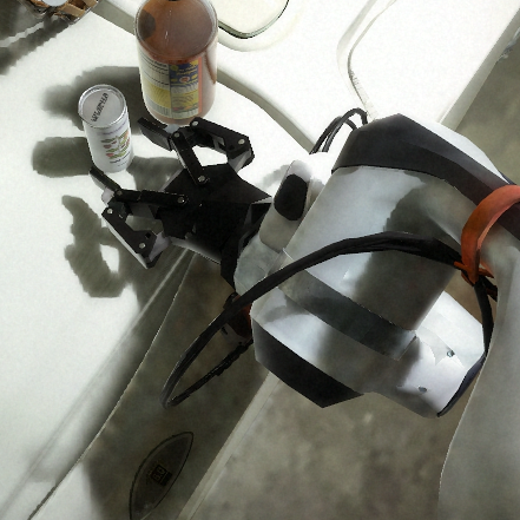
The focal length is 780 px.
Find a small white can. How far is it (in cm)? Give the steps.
Location: (107, 143)
Opposite edges: (86, 135), (128, 122)
Span in the image = √((128 − 86)² + (135 − 122)²) = 44 px
True span ≈ 3.9 cm
Depth = focal length × true span / span in the image = 780 × 3.9 / 44 = 69.1 cm
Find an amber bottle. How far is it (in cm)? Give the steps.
Location: (166, 27)
Opposite edges: (137, 56), (216, 56)
Span in the image = 216 − 137 = 79 px
True span ≈ 6.8 cm
Depth = focal length × true span / span in the image = 780 × 6.8 / 79 = 67.1 cm
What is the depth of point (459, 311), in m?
0.523
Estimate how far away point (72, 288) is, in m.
0.710
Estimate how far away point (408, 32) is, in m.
0.817
